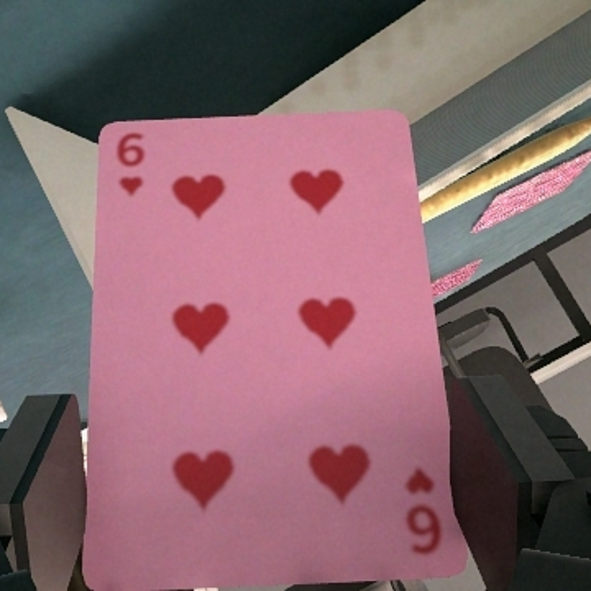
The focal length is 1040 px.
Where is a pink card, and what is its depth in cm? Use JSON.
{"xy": [263, 462], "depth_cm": 16.1}
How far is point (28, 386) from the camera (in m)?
0.64
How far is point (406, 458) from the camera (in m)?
0.16
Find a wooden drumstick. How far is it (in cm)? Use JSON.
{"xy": [549, 150], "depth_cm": 67.1}
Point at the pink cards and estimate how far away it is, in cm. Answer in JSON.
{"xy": [555, 179], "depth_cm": 82.0}
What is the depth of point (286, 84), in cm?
41.2
